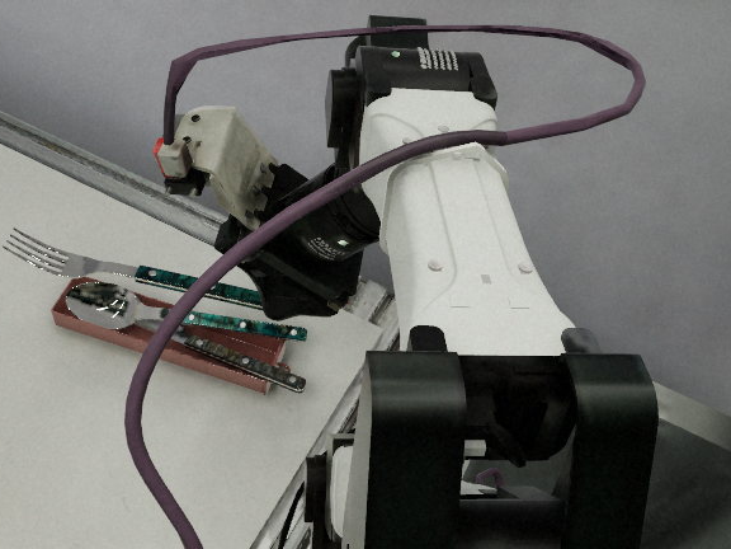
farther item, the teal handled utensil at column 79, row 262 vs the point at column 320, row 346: The point at column 320, row 346
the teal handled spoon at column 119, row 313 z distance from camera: 30.2 inches
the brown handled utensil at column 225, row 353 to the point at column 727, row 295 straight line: 16.9 inches
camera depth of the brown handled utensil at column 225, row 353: 29.1 inches
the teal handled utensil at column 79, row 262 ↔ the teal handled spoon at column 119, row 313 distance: 4.4 inches
